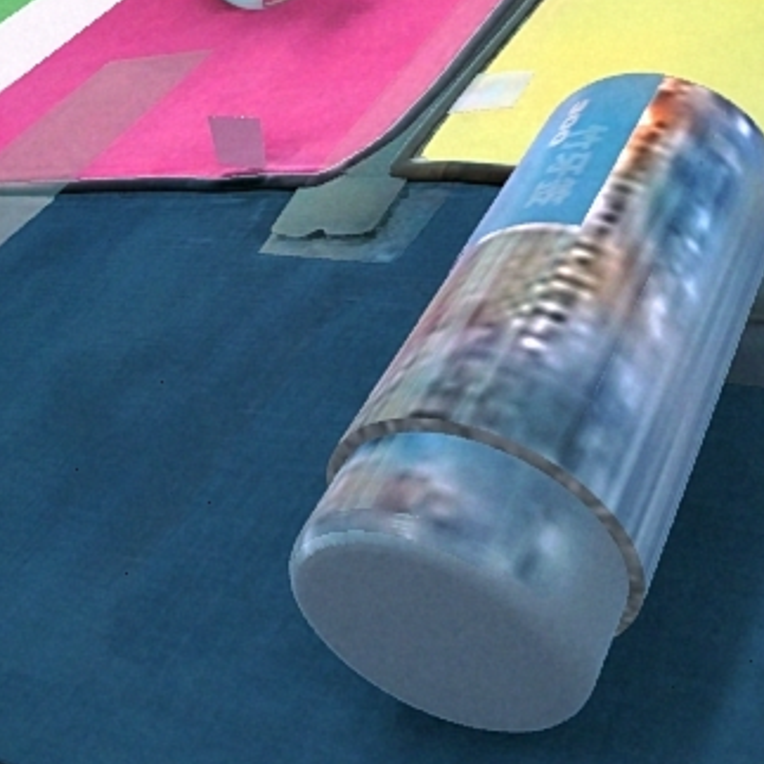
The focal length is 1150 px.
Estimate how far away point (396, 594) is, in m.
0.159
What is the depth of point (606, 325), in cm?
17.3
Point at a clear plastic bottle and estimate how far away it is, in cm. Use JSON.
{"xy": [585, 344], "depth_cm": 17.0}
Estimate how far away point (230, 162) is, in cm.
36.9
